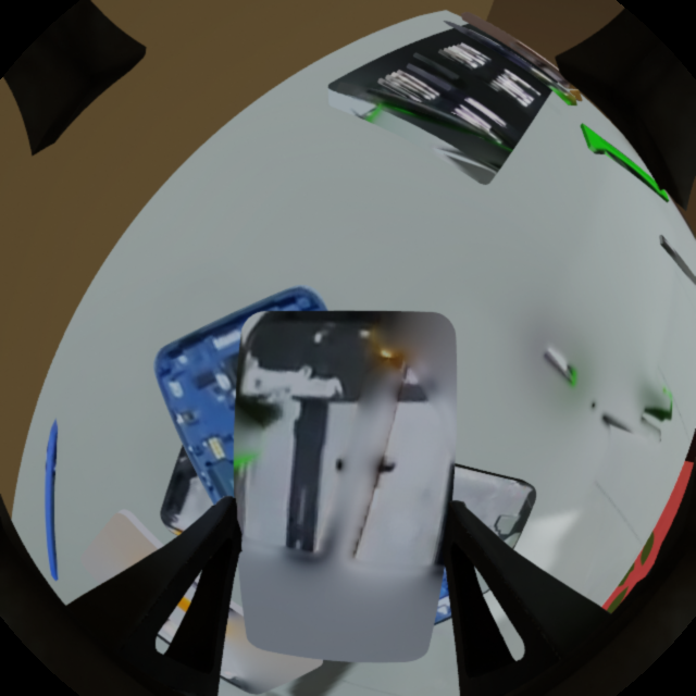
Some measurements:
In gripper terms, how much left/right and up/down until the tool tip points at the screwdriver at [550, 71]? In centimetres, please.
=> right 17.4 centimetres / up 25.2 centimetres
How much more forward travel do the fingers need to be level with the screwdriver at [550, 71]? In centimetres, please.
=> around 15.2 centimetres
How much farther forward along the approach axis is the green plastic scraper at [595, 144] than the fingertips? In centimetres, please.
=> around 13.5 centimetres
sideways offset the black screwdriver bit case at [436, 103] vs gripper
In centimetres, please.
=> right 5.4 centimetres
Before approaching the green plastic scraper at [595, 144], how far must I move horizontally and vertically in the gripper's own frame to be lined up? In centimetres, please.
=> right 20.3 centimetres / up 18.4 centimetres
